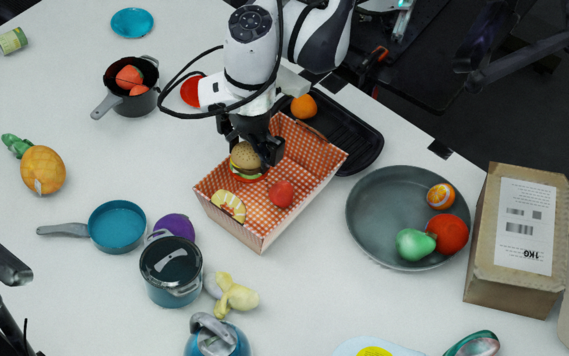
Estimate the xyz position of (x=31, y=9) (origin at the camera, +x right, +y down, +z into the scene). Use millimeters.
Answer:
(-601, -401, 2092)

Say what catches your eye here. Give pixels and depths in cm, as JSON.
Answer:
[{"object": "teal frying pan", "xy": [127, 228], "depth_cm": 172.5}, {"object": "toy pineapple", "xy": [42, 173], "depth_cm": 171.4}, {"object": "green toy fruit", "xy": [417, 245], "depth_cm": 165.0}, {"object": "yellow plush banana", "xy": [248, 301], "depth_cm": 158.1}]

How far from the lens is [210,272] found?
63.85 inches

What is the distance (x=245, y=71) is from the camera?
139.3cm

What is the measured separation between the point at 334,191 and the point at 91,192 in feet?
1.611

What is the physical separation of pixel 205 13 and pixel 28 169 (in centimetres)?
62.5

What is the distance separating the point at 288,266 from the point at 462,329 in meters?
0.344

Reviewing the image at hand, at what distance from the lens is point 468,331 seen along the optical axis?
5.321 ft

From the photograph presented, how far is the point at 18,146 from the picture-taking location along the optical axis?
177.4 cm

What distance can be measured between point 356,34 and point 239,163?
0.616m

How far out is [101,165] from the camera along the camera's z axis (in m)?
1.820

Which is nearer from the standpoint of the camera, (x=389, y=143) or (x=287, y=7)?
(x=287, y=7)

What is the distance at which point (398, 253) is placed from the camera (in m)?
1.711

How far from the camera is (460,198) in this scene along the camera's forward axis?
5.774 feet

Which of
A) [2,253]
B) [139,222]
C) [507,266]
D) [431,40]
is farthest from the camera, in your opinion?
[431,40]

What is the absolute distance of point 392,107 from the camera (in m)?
2.977

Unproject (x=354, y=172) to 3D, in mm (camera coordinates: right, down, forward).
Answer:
(142, -11, 1796)

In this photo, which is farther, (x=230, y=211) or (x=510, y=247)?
(x=230, y=211)
